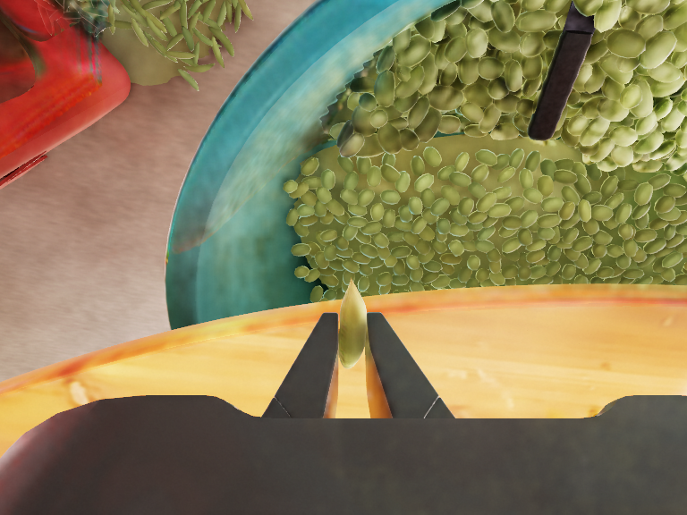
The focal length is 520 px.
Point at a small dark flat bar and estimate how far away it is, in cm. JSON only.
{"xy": [557, 82], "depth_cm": 25.5}
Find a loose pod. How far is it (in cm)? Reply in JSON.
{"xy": [350, 342], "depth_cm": 13.2}
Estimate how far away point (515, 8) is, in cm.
25.7
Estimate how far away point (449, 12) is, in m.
0.248
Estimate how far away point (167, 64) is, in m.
0.872
